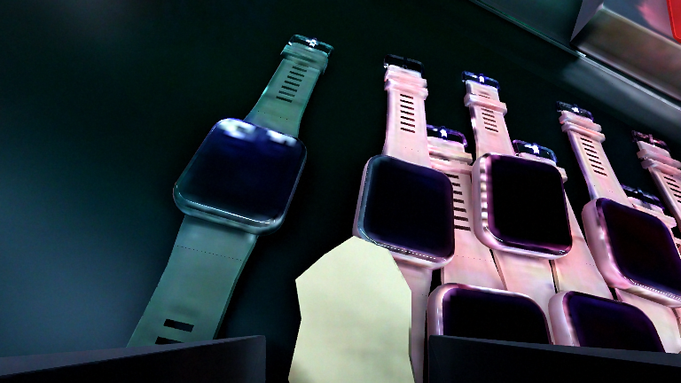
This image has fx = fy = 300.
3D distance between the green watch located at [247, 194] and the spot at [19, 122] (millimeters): 93
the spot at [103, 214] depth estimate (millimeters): 100
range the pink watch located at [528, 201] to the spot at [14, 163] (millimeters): 192
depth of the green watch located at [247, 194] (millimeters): 101
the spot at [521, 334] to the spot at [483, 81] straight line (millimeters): 161
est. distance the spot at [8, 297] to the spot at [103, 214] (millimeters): 30
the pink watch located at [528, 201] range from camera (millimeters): 122
